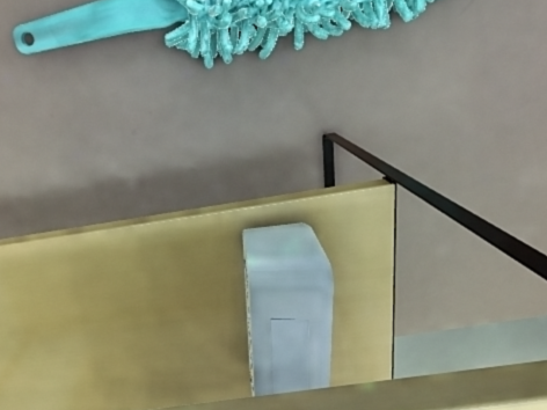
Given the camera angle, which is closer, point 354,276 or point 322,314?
point 322,314

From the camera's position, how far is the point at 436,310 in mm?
544

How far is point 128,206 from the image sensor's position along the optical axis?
43.0cm

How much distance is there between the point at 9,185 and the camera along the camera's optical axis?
399mm

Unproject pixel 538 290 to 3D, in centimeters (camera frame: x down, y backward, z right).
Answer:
(10.4, -55.5, 30.0)

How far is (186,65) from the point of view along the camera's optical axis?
395mm

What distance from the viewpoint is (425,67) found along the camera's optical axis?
44.0 centimetres

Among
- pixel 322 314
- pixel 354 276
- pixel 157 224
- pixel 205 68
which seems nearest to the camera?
pixel 322 314

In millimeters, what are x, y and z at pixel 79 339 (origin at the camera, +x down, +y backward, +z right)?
(105, -294, -153)

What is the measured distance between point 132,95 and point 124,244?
0.184 metres

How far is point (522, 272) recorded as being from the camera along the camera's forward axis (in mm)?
543

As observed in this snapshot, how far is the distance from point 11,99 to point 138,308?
10.02 inches

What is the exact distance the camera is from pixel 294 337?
237 mm

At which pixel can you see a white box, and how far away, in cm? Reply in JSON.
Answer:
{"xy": [271, 264], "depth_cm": 23.1}

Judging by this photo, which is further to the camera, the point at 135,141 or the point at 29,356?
the point at 135,141

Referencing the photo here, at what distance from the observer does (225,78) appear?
406 millimetres

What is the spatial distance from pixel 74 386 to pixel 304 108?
332mm

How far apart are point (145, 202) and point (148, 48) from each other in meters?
0.154
